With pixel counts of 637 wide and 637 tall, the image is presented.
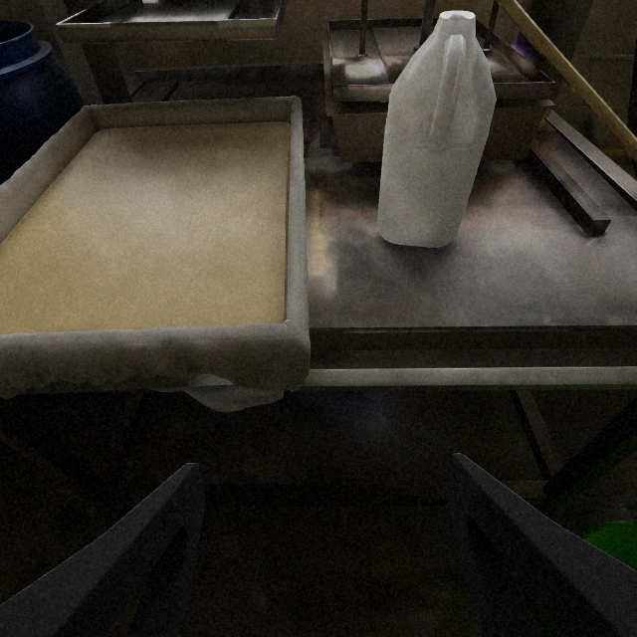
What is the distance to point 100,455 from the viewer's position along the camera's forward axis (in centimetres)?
119.7

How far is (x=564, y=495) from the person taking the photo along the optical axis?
818 millimetres

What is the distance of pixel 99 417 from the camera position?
1284 mm

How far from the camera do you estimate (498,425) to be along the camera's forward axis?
1.224 metres

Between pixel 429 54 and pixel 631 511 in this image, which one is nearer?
pixel 429 54

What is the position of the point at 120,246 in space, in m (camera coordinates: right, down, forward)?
(-0.217, -0.079, 0.437)

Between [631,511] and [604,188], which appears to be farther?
[631,511]

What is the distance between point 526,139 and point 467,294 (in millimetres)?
378

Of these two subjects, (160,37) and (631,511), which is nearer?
(160,37)

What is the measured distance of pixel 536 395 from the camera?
1291 millimetres

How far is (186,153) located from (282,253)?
289 millimetres

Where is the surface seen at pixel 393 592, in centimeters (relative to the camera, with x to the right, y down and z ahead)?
(17.8, 64.9, 94.1)

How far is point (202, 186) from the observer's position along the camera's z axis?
0.522m

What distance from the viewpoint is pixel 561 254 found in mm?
525

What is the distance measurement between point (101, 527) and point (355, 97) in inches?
46.74

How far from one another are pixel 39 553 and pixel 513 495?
4.371ft

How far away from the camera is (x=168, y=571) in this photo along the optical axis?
0.294ft
